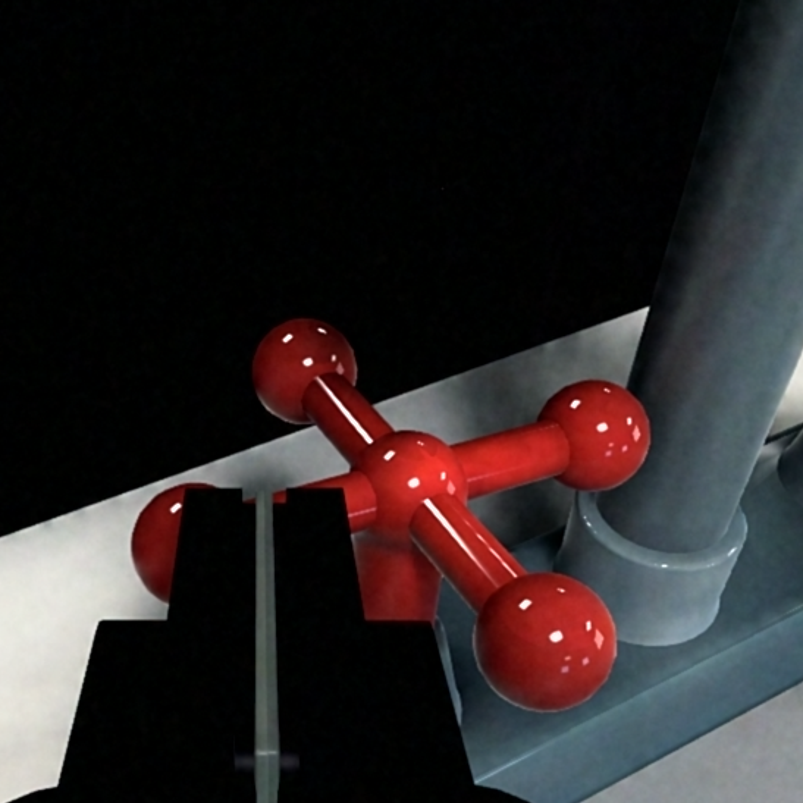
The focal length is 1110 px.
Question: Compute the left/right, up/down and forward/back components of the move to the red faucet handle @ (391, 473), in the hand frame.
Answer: 1.3 cm right, then 1.1 cm up, then 1.1 cm forward

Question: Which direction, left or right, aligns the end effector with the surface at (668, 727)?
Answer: right

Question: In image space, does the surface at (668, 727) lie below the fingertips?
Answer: yes

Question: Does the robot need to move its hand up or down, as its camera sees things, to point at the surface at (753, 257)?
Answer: up

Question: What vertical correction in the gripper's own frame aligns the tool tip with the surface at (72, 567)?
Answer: 3.5 cm down

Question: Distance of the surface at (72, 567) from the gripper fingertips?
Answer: ~8.8 cm

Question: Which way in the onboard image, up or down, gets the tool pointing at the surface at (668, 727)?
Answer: down

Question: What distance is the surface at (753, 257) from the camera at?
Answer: ~11.3 cm

